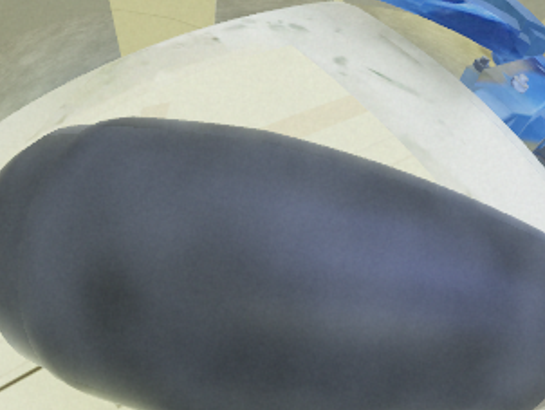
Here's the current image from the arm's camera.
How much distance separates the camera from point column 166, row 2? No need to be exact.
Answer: It's 52 cm away.
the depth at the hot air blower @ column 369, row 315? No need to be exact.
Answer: Looks like 4 cm.
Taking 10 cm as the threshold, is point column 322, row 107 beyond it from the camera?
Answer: yes
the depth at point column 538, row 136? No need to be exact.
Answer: The camera is 29 cm from point column 538, row 136.
